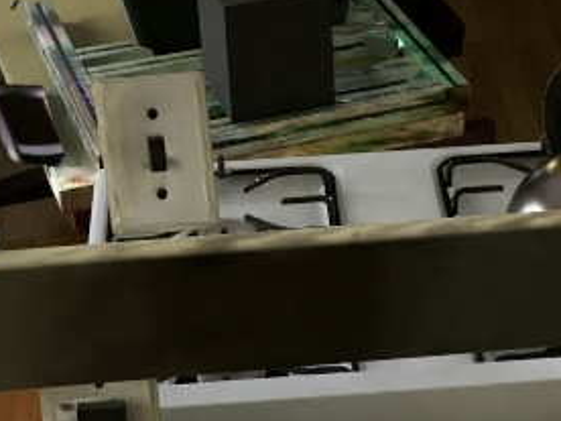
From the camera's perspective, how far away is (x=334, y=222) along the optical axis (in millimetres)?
1809

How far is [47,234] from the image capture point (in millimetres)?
3673

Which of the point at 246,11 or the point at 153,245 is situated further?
the point at 246,11

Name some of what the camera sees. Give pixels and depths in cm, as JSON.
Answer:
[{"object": "burner grate", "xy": [328, 175], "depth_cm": 185.2}, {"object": "silver kettle", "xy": [551, 177], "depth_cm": 156.0}]

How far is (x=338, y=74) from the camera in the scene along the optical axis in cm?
246.4

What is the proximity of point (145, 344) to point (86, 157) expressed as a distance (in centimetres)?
111.8

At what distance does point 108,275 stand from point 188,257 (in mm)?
55

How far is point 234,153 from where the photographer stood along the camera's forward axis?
7.734 ft

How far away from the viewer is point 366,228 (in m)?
1.261

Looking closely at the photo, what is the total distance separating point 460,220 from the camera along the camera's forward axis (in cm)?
126.2

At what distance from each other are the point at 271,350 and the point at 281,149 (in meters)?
1.097

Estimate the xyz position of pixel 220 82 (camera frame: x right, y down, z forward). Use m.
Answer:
(-0.078, -0.166, 2.372)

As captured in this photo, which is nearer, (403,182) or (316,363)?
(316,363)

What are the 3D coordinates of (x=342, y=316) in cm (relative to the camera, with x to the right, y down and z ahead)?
(4.3, 7.4, 127.5)

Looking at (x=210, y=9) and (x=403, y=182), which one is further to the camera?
(x=210, y=9)

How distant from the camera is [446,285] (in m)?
1.266

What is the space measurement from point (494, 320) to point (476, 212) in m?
0.582

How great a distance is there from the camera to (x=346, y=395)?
1393 mm
